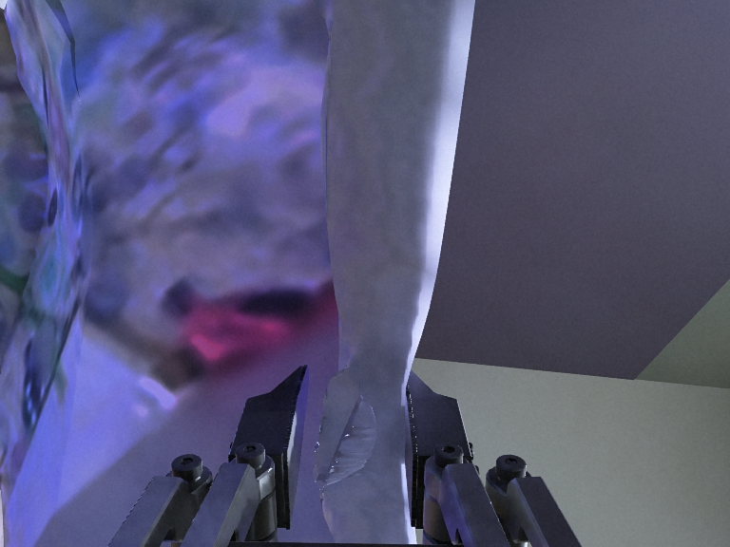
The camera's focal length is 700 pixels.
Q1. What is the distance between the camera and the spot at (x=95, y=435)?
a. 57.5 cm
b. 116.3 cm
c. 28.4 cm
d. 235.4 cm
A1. c. 28.4 cm

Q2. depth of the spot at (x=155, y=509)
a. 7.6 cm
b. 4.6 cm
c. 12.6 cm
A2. c. 12.6 cm

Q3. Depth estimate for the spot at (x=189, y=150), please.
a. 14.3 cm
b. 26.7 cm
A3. b. 26.7 cm

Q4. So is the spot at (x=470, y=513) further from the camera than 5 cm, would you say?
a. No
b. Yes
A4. b. Yes

